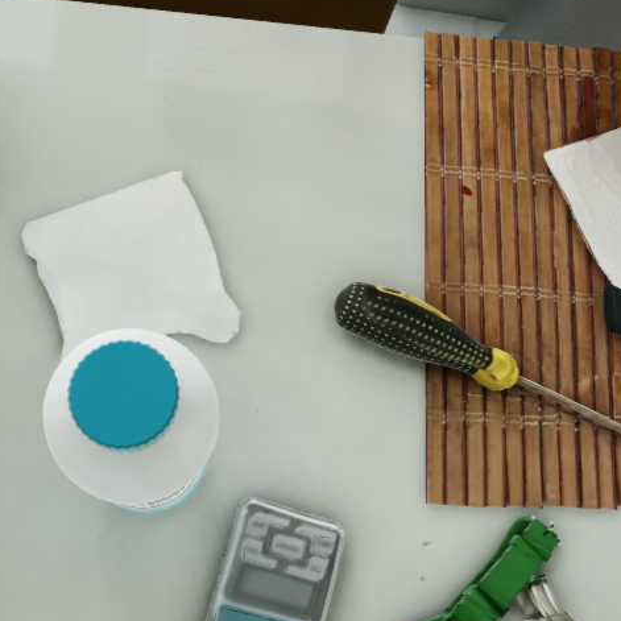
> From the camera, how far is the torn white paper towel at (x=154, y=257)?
49.1 cm from the camera.
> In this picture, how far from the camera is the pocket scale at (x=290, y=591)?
Looks like 44.9 cm.
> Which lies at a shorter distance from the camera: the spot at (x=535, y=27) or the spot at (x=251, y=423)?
The nearer one is the spot at (x=251, y=423).
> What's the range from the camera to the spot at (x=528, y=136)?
Around 55.4 cm.
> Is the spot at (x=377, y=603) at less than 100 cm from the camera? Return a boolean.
true
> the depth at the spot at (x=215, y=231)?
I'd estimate 50.7 cm.
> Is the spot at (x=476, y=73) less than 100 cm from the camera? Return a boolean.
true
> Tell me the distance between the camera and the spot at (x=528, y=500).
Around 49.9 cm.
